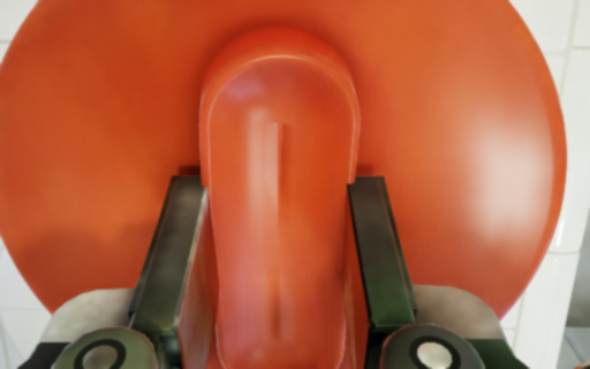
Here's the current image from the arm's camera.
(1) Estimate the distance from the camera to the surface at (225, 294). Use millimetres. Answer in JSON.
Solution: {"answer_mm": 112}
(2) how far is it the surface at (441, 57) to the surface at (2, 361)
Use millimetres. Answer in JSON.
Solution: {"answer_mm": 528}
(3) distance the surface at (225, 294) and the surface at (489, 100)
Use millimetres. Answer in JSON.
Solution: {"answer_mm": 63}
